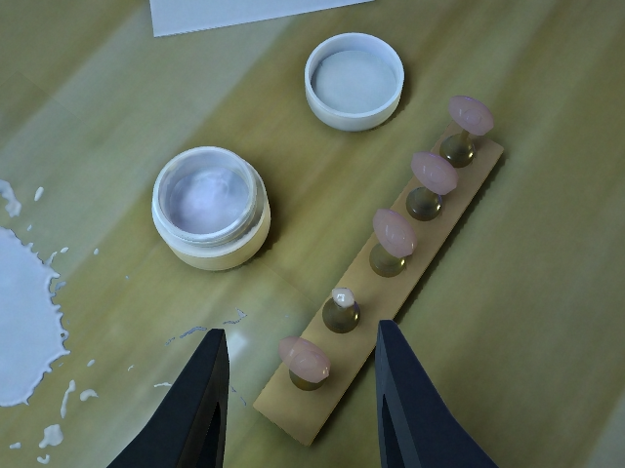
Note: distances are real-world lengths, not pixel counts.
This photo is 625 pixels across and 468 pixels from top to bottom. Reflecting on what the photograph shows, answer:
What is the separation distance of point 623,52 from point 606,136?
0.117ft

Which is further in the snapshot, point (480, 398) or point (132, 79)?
point (132, 79)

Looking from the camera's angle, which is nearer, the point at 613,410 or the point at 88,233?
the point at 613,410

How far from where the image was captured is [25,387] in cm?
18.0

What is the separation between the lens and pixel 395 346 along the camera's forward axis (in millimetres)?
115

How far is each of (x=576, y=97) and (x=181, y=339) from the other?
0.156 metres

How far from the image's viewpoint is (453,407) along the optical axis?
177mm

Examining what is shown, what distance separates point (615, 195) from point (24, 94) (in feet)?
0.674

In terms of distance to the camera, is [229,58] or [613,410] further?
[229,58]

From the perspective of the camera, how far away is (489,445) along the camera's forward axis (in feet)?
0.570

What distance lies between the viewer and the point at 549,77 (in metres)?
0.213

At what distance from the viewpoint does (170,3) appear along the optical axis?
0.732ft

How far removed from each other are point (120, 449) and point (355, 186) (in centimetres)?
10.8

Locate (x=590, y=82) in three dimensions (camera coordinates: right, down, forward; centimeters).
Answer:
(9.7, -5.3, 21.3)

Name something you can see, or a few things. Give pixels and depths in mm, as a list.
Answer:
- white jar lid (350,96): 208 mm

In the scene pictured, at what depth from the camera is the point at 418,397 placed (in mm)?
100

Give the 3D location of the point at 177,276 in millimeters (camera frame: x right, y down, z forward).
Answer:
(-43, 13, 192)

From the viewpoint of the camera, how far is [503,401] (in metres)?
0.178
